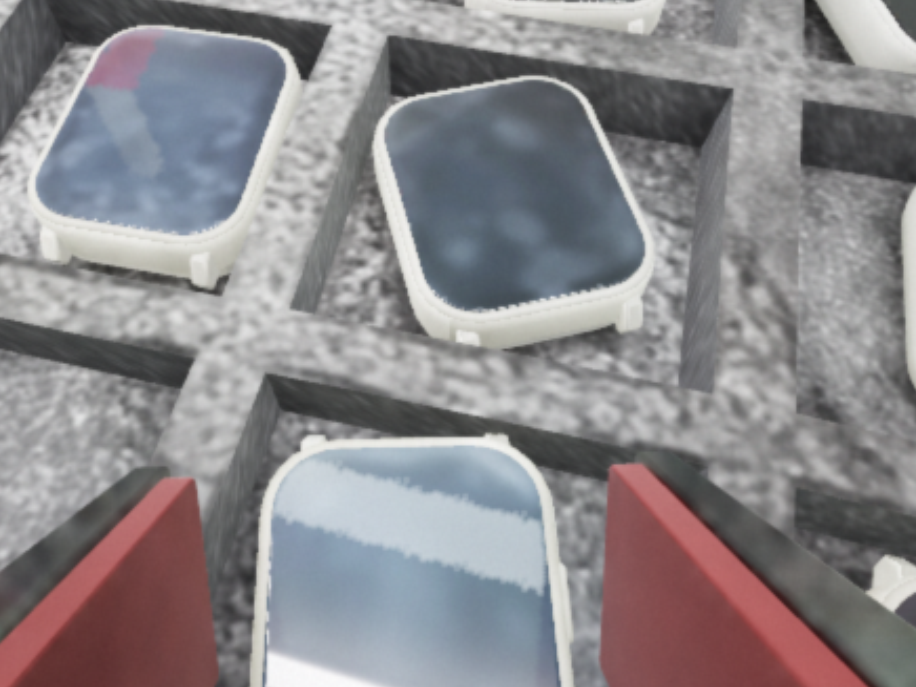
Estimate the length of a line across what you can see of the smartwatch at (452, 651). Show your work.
Real span ≈ 3.7 cm
Edges: (252, 654), (569, 650)
Span in pixels = √((569 - 252)² + (654 - 650)²) = 317 px
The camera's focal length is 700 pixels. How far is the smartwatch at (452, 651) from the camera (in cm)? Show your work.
Distance from the camera = focal length × real span / span in pixels = 700 × 3.7 / 317 = 8.2 cm
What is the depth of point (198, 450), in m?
0.092
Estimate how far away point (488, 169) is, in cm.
11.2
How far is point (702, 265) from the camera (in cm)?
11.1
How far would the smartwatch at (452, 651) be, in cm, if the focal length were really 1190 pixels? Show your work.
Distance from the camera = focal length × real span / span in pixels = 1190 × 3.7 / 317 = 13.9 cm
